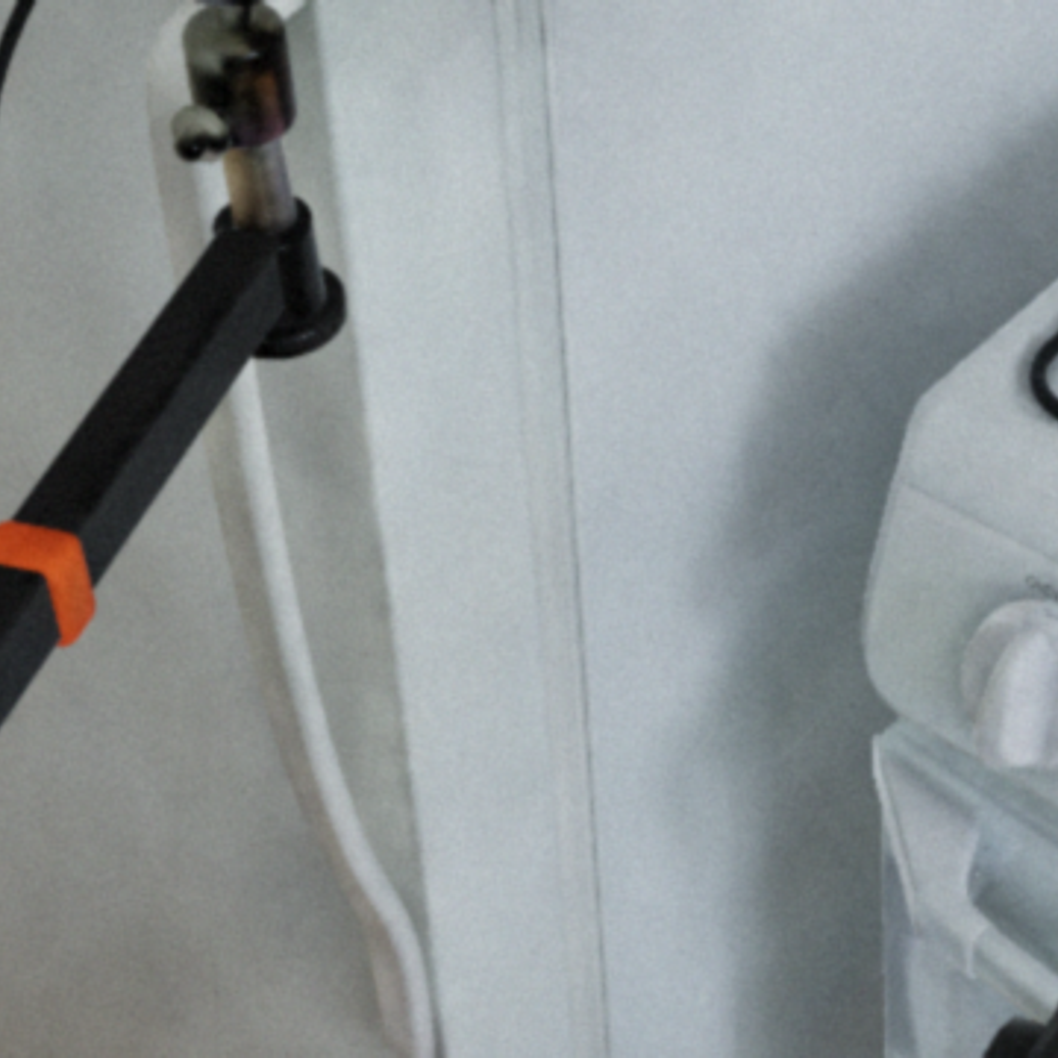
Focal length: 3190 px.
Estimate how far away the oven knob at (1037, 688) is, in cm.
112.6
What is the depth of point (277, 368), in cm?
105.5
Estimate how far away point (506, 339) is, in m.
1.078
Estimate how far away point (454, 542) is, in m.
1.109
